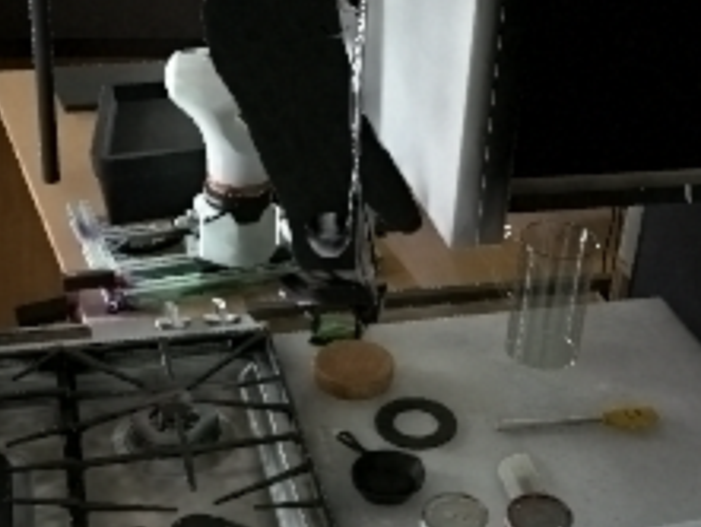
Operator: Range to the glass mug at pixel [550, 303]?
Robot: ~1.70 m.
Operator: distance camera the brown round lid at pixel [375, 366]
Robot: ~1.71 m.
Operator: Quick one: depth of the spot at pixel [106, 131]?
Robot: ~2.36 m.
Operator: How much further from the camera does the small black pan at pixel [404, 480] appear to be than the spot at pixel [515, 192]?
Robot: ~0.50 m.
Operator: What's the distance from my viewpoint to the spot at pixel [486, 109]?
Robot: ~0.98 m.
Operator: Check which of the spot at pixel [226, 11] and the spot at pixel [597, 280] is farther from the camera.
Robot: The spot at pixel [597, 280].
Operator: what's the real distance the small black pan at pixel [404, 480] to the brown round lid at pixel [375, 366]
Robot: ~0.22 m.
